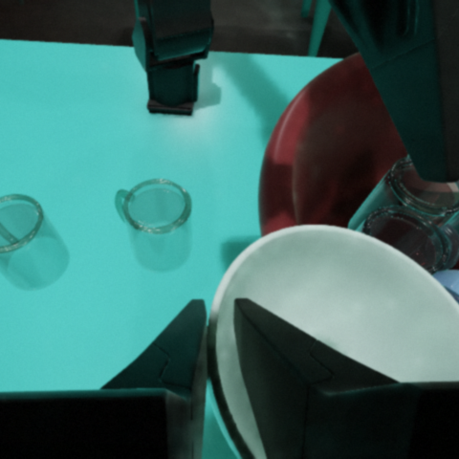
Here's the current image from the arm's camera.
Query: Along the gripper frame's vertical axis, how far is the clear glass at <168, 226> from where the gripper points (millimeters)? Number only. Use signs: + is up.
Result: -18
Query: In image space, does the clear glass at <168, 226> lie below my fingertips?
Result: no
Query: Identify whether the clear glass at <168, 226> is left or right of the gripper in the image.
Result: left
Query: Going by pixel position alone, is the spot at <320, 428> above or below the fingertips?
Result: below
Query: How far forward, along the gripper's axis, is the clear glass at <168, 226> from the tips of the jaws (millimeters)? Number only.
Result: 179
